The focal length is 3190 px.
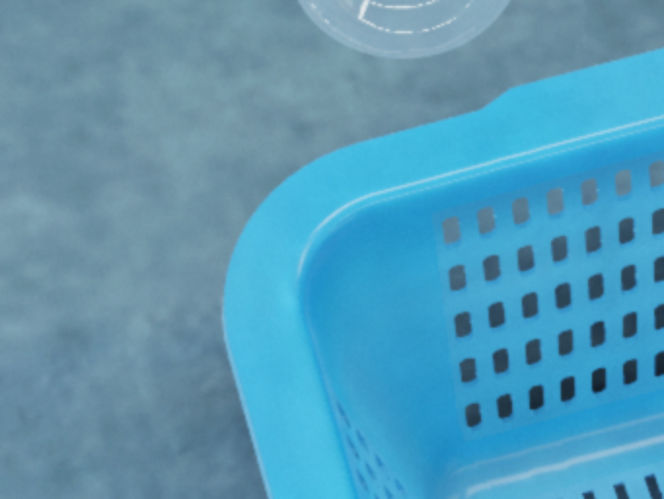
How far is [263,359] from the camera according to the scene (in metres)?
0.643

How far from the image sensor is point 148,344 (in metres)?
0.761

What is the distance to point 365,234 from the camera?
26.11 inches

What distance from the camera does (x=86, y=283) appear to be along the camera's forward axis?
2.522 ft

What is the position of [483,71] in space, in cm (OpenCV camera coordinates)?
(3.8, -4.4, 78.7)

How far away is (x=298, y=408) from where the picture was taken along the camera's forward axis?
63.7cm

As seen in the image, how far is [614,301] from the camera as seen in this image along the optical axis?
70.6 cm

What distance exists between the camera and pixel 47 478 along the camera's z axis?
0.748 metres

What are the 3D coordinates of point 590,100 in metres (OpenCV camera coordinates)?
(0.054, -0.031, 0.664)

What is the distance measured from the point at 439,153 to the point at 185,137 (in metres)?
0.137

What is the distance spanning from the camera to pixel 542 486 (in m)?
0.737

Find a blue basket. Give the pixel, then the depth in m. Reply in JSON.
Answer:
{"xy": [326, 390], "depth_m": 0.641}
